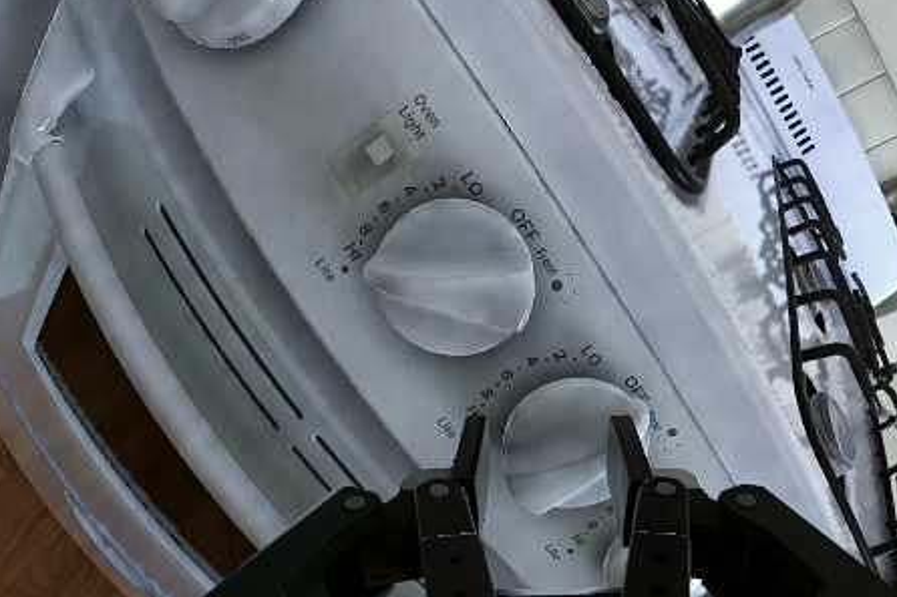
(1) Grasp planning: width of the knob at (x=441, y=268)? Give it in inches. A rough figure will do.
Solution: To grasp the knob at (x=441, y=268), the gripper must open about 2 in.
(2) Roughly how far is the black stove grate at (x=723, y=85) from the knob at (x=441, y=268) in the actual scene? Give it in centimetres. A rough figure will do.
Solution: Straight-line distance, the black stove grate at (x=723, y=85) to the knob at (x=441, y=268): 15 cm.
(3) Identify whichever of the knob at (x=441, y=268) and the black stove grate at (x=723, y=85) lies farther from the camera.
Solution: Looking at the knob at (x=441, y=268) and the black stove grate at (x=723, y=85), the one further back is the black stove grate.
